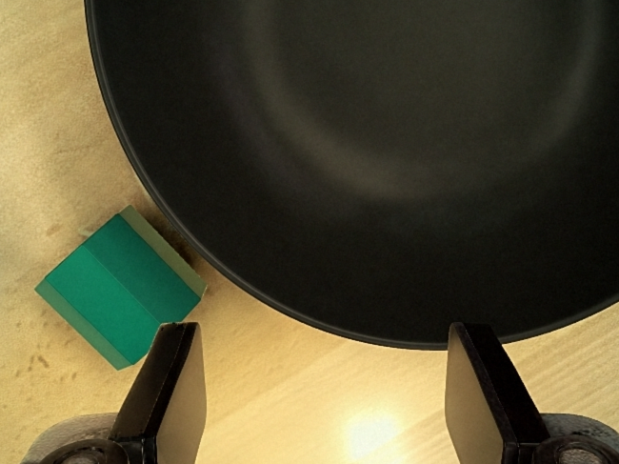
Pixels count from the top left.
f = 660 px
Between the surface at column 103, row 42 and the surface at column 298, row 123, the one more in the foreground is the surface at column 103, row 42.
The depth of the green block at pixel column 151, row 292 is 20.1 cm.
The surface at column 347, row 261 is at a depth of 20.0 cm.
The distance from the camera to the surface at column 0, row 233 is 23.1 cm.
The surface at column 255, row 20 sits 20.9 cm from the camera.
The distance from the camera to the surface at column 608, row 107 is 20.6 cm.
